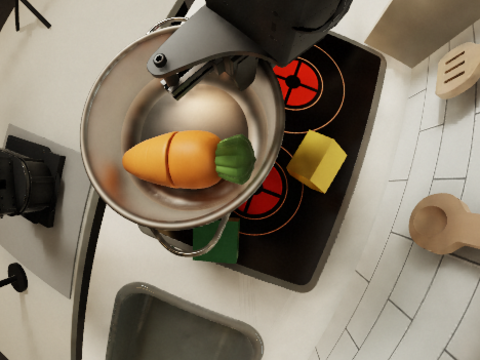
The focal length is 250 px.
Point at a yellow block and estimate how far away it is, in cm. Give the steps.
Location: (313, 152)
Edge pixels: (297, 148), (337, 172)
Span in pixels = √((337 - 297)² + (172 - 148)²) = 47 px
Physical span ≈ 4.0 cm
Distance from the camera = focal length × physical span / span in pixels = 250 × 4.0 / 47 = 21.3 cm
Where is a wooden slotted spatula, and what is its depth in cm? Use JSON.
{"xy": [457, 69], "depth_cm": 10.9}
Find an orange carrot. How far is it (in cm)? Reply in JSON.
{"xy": [154, 162], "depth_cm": 14.2}
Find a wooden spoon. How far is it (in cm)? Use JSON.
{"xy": [435, 229], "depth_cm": 11.8}
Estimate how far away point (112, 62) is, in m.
0.125
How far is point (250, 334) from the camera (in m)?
0.237
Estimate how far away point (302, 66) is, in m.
0.224
